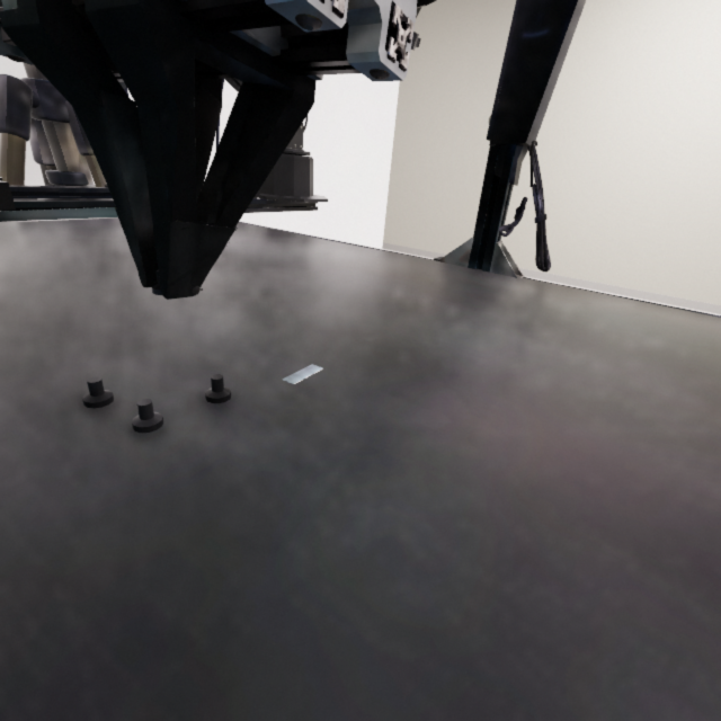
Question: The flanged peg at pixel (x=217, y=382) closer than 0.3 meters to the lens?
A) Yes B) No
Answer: A)

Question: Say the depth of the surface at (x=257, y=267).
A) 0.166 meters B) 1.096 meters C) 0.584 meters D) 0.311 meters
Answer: D)

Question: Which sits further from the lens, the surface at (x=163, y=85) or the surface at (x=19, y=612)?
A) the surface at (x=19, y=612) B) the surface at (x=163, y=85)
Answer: B)

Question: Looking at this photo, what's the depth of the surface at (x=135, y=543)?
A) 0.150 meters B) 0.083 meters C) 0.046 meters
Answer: B)

